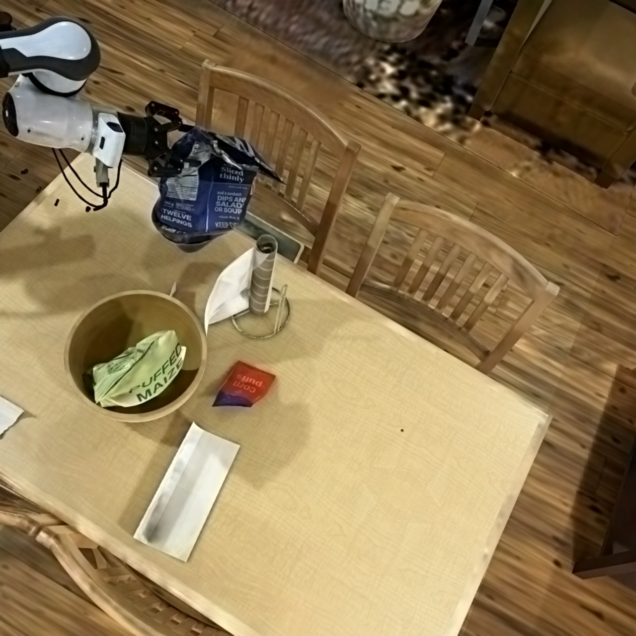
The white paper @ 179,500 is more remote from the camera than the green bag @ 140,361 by 23 cm.
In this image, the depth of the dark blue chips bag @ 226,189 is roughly 145 cm.
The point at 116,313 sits 142 cm from the camera.
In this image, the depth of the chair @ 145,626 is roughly 115 cm.
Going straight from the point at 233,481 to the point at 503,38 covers 203 cm.
